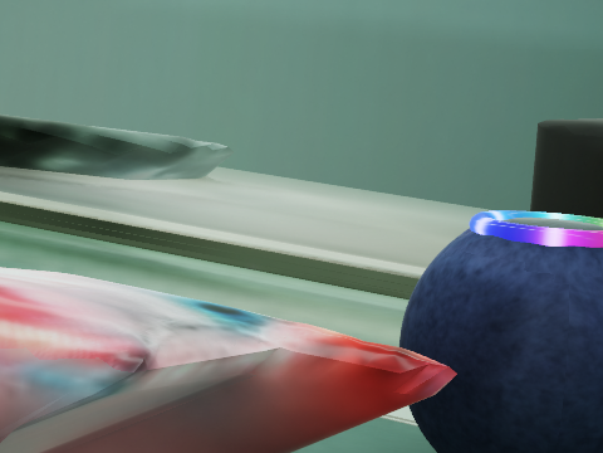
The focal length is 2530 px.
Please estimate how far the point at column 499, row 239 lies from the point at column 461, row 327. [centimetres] 4.4 cm
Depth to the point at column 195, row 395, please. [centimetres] 101.0 cm
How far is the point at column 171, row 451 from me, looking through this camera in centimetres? 103.9 cm
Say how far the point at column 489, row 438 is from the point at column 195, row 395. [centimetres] 14.6 cm
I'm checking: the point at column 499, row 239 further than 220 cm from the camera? no
